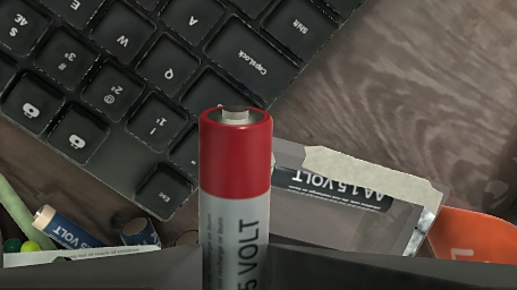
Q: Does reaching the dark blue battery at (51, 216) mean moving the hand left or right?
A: left
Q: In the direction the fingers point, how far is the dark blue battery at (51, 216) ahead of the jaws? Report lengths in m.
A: 0.10
